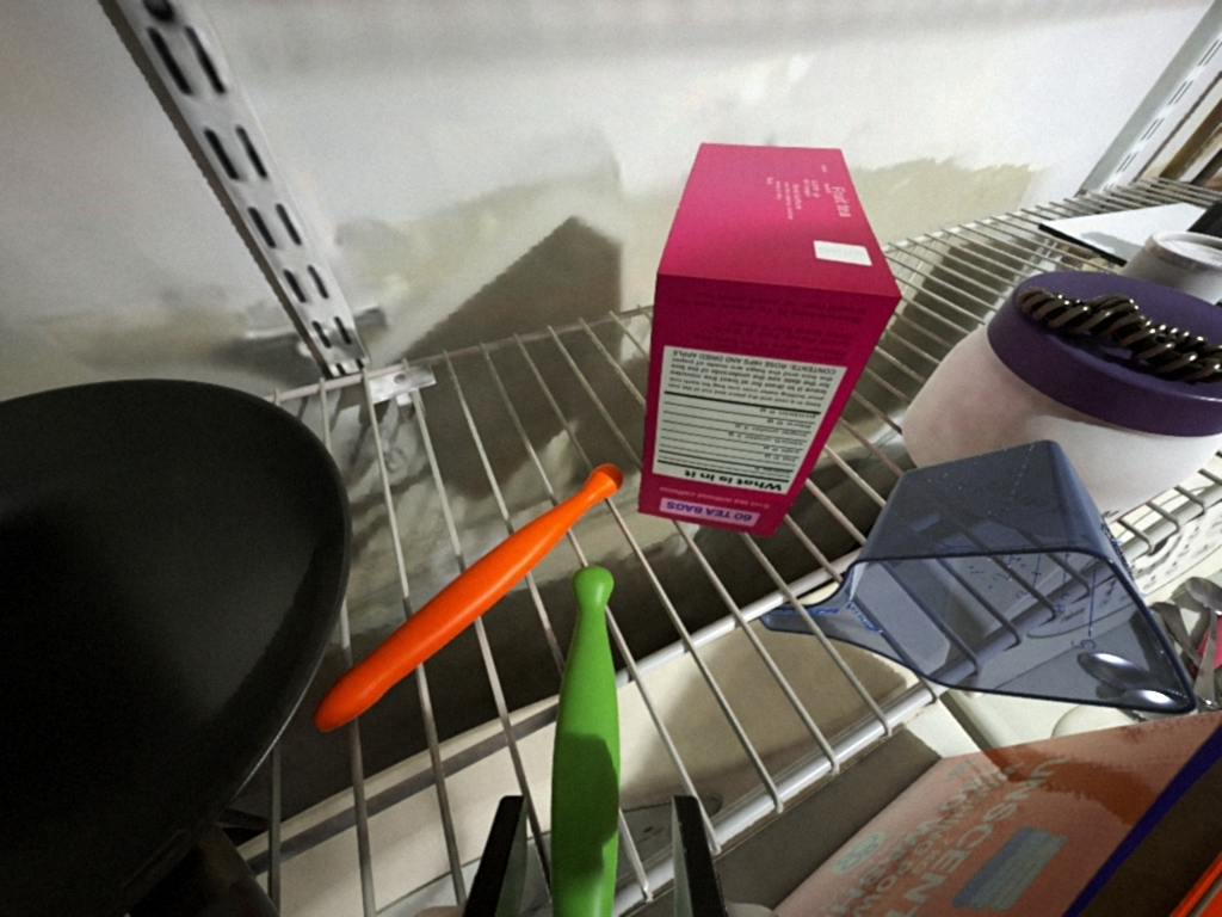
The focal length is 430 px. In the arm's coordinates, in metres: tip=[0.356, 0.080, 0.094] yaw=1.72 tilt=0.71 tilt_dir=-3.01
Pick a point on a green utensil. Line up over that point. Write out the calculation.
Green utensil: pixel (585, 851)
Going straight down, the gripper lands at: (600, 825)
Offset right in the picture: about -0.004 m
Offset up in the picture: about -0.006 m
Picture right, in the arm's axes = (cos(yaw), sin(yaw)) = (cos(1.72), sin(1.72)) = (-0.149, 0.989)
Picture up, in the arm's axes = (-sin(yaw), cos(yaw)) = (-0.989, -0.149)
Move = offset right * picture right + offset up * picture up = -0.004 * (-0.149, 0.989) + (-0.006) * (-0.989, -0.149) = (0.007, -0.003) m
New position = tip + move = (0.356, 0.080) + (0.007, -0.003) = (0.363, 0.077) m
Distance to move = sqrt(0.007^2 + (-0.003)^2) = 0.008 m
Lined up already (within 0.02 m)? 0.008 < 0.02, so yes
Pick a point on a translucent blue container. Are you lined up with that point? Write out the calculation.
Translucent blue container: pixel (1049, 576)
Going straight down, the gripper lands at: (600, 825)
Offset right in the picture: about 0.173 m
Offset up in the picture: about 0.074 m
Picture right, in the arm's axes = (cos(yaw), sin(yaw)) = (cos(1.72), sin(1.72)) = (-0.149, 0.989)
Picture up, in the arm's axes = (-sin(yaw), cos(yaw)) = (-0.989, -0.149)
Move = offset right * picture right + offset up * picture up = 0.173 * (-0.149, 0.989) + 0.074 * (-0.989, -0.149) = (-0.099, 0.160) m
New position = tip + move = (0.356, 0.080) + (-0.099, 0.160) = (0.257, 0.240) m
Distance to move = sqrt((-0.099)^2 + 0.160^2) = 0.188 m
Lined up (within 0.02 m)? 0.188 >= 0.02, so no
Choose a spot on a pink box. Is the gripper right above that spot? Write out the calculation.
Pink box: pixel (804, 252)
Going straight down, the gripper lands at: (600, 825)
Offset right in the picture: about 0.061 m
Offset up in the picture: about 0.133 m
Picture right, in the arm's axes = (cos(yaw), sin(yaw)) = (cos(1.72), sin(1.72)) = (-0.149, 0.989)
Picture up, in the arm's axes = (-sin(yaw), cos(yaw)) = (-0.989, -0.149)
Move = offset right * picture right + offset up * picture up = 0.061 * (-0.149, 0.989) + 0.133 * (-0.989, -0.149) = (-0.141, 0.041) m
New position = tip + move = (0.356, 0.080) + (-0.141, 0.041) = (0.215, 0.121) m
Distance to move = sqrt((-0.141)^2 + 0.041^2) = 0.147 m
Lined up (within 0.02 m)? 0.147 >= 0.02, so no
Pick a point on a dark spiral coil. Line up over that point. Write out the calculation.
Dark spiral coil: pixel (1127, 322)
Going straight down, the gripper lands at: (600, 825)
Offset right in the picture: about 0.185 m
Offset up in the picture: about 0.137 m
Picture right, in the arm's axes = (cos(yaw), sin(yaw)) = (cos(1.72), sin(1.72)) = (-0.149, 0.989)
Picture up, in the arm's axes = (-sin(yaw), cos(yaw)) = (-0.989, -0.149)
Move = offset right * picture right + offset up * picture up = 0.185 * (-0.149, 0.989) + 0.137 * (-0.989, -0.149) = (-0.163, 0.163) m
New position = tip + move = (0.356, 0.080) + (-0.163, 0.163) = (0.193, 0.243) m
Distance to move = sqrt((-0.163)^2 + 0.163^2) = 0.231 m
Lined up already (within 0.02 m)? 0.231 >= 0.02, so no
